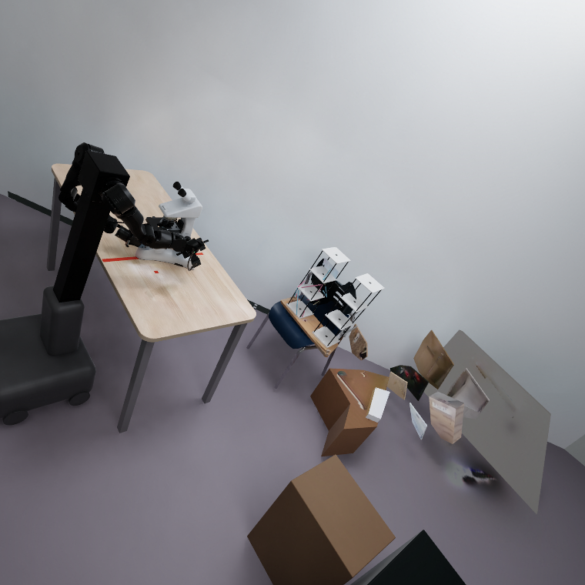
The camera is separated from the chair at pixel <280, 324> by 2.69 metres.
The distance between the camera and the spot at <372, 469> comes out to 2.62 metres.
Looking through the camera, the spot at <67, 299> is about 1.93 metres away.
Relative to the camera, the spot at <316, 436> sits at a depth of 2.64 metres.
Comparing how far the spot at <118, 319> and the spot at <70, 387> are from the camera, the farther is the spot at <118, 319>.
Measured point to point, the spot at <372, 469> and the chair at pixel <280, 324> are 1.08 metres apart.
